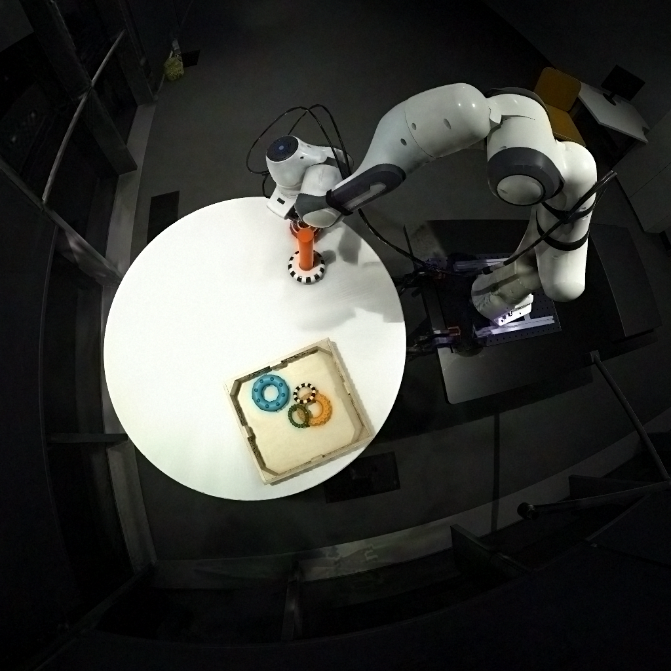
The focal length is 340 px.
| farther from camera (pixel x=535, y=319 vs the blue ring located at x=265, y=404) | Pixel x=535, y=319. |
| farther from camera (pixel x=281, y=259 vs pixel x=512, y=293) | Pixel x=281, y=259. |
| farther from camera (pixel x=443, y=105 vs pixel x=156, y=413) | Pixel x=156, y=413. |
| depth to the orange post located at x=310, y=265 | 90 cm. |
